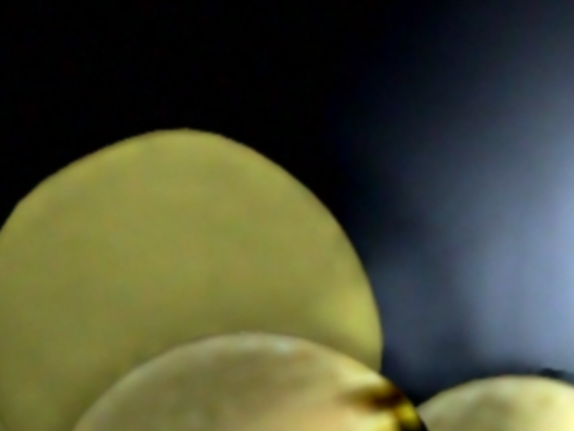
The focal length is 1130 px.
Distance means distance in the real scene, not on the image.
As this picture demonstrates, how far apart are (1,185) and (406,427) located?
40mm

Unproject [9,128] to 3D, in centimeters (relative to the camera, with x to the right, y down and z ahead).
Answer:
(-2.3, -0.7, 9.6)

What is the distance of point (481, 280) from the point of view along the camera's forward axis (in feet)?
0.33

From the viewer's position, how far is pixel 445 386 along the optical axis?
102mm

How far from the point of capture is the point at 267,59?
0.314 feet

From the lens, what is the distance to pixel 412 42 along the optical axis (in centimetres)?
9.6

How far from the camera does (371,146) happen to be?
0.10 metres

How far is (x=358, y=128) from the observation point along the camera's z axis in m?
0.10

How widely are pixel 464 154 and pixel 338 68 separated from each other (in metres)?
0.01

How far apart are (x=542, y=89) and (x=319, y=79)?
0.063ft

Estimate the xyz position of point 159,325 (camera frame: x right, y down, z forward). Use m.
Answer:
(-0.011, 0.009, 0.094)

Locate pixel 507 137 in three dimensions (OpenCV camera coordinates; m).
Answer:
(0.019, -0.007, 0.098)

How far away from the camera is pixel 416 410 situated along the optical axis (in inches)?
3.83

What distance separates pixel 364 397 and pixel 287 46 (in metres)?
0.03

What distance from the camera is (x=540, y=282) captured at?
0.10 metres

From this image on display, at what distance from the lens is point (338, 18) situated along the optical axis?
9.5 cm
